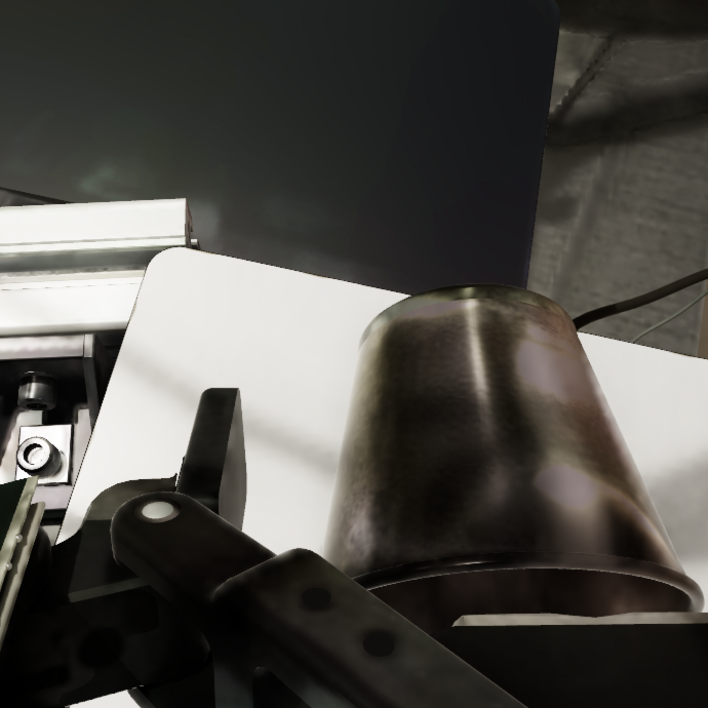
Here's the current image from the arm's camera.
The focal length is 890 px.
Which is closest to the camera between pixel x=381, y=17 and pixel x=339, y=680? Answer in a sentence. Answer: From the camera's viewpoint, the closer of pixel x=381, y=17 and pixel x=339, y=680 is pixel x=339, y=680.
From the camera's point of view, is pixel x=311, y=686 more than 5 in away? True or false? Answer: false
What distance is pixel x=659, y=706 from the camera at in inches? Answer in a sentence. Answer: The camera sees pixel x=659, y=706 at a depth of 3.4 in.
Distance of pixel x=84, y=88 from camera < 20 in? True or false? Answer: true
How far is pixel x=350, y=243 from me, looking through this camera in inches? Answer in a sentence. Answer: Seen from the camera, pixel x=350, y=243 lies at a depth of 11.8 in.
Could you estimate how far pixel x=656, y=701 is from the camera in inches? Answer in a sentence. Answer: The camera is separated from pixel x=656, y=701 by 3.5 in.
